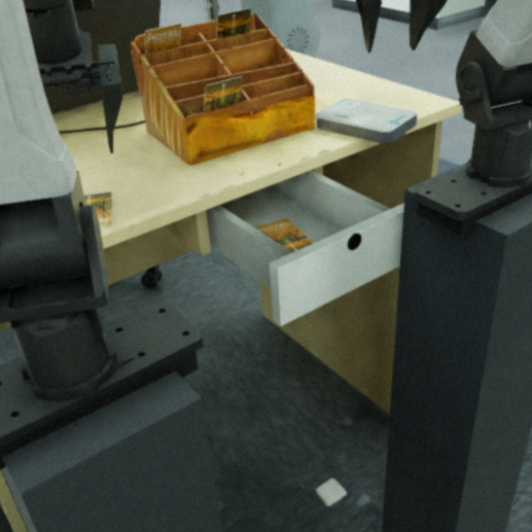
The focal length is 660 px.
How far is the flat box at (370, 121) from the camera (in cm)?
93.7
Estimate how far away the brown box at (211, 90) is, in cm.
93.6
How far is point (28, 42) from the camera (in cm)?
40.9
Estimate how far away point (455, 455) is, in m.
0.873
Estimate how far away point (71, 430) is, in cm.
47.9
